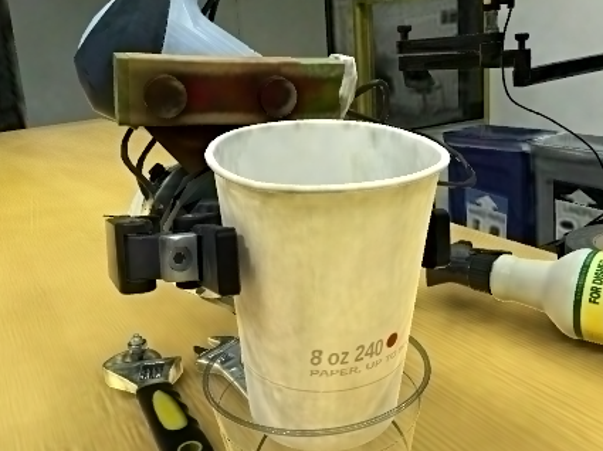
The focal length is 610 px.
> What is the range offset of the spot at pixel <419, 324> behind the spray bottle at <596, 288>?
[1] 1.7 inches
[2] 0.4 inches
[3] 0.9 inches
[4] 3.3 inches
4
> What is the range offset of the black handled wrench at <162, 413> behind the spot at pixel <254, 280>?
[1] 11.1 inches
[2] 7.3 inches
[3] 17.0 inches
2
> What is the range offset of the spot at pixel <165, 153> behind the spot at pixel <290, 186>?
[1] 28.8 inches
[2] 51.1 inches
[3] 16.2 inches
2
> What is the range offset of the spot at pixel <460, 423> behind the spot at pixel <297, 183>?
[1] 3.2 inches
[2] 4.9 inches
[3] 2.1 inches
2
